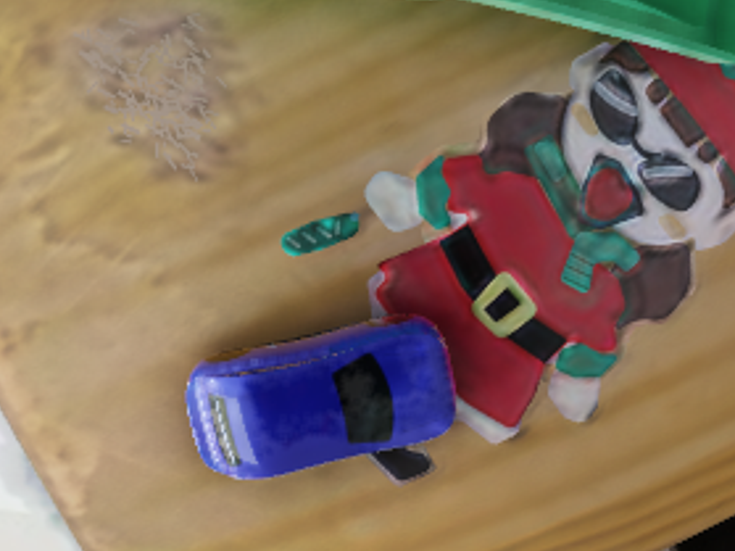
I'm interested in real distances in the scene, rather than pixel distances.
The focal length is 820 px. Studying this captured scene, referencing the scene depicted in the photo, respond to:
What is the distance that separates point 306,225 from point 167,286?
4.1cm

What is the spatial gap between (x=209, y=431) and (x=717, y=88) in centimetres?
16.1

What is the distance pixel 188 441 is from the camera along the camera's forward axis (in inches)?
8.89

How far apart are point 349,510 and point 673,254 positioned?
114mm

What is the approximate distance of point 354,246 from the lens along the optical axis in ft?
0.697

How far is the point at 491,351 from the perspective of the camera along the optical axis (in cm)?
21.9

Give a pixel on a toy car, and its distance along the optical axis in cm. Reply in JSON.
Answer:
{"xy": [272, 415], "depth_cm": 19.9}

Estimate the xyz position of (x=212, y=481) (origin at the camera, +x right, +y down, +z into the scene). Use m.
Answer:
(-0.043, 0.059, 0.229)

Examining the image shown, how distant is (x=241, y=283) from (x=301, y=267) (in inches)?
0.66

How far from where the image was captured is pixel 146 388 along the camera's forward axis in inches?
8.75

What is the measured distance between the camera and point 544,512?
23.0 centimetres

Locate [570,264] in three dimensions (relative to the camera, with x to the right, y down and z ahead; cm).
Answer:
(5.4, -0.2, 21.3)

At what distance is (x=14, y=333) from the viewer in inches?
8.62

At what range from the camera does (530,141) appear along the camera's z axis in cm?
20.6

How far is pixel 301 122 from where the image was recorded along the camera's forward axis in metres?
0.205
